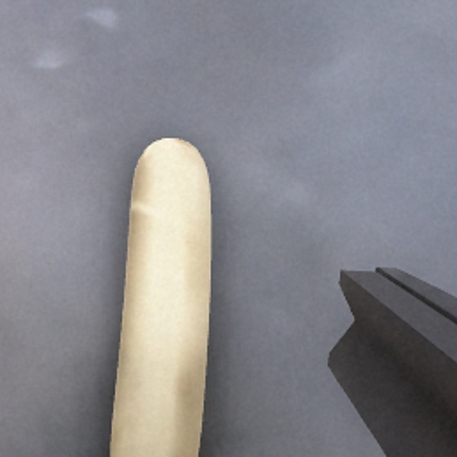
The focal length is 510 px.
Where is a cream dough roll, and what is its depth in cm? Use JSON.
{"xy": [149, 440], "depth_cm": 13.1}
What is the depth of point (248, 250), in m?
0.18
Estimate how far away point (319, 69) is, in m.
0.21
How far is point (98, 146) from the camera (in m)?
0.19
